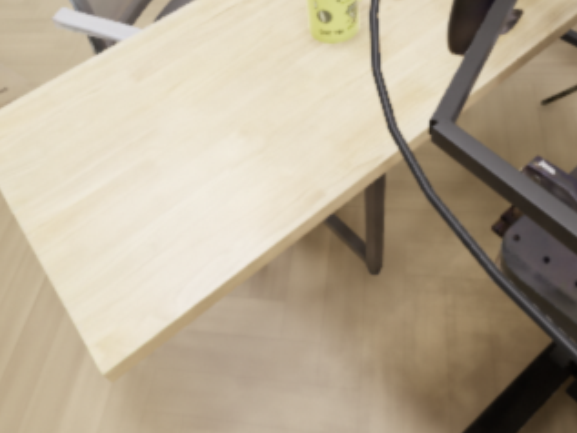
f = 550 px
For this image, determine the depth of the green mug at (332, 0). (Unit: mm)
about 799 mm

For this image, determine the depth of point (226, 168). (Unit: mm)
about 759 mm

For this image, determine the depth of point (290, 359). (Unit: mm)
about 1305 mm

